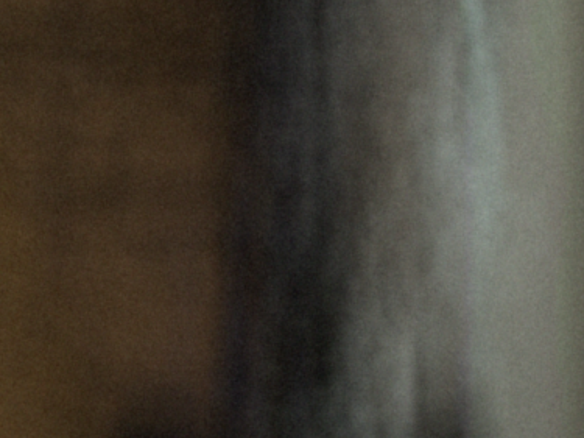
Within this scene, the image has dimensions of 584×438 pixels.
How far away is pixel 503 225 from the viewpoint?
0.363 ft

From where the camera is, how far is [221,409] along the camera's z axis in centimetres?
10.7

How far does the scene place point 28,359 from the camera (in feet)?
0.37

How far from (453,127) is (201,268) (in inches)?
1.04

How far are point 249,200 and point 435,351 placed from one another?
0.071ft

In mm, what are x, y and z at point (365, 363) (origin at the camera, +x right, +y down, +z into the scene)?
(7, 13, 106)

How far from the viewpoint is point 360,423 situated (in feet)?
0.35

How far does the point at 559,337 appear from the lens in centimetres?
11.3

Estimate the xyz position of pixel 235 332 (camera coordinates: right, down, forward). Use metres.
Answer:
(-0.005, 0.010, 0.107)

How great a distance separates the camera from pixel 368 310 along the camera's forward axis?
0.350 feet

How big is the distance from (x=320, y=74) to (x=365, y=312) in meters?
0.02

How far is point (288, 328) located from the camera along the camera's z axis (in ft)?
0.35

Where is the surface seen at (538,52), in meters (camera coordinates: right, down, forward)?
(0.023, -0.016, 0.115)

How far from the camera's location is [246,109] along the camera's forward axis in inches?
4.30

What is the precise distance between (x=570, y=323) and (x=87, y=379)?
4.6 cm

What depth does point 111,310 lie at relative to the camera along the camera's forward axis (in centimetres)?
11.1

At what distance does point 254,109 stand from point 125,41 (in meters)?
0.01

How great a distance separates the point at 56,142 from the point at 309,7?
2.7 centimetres
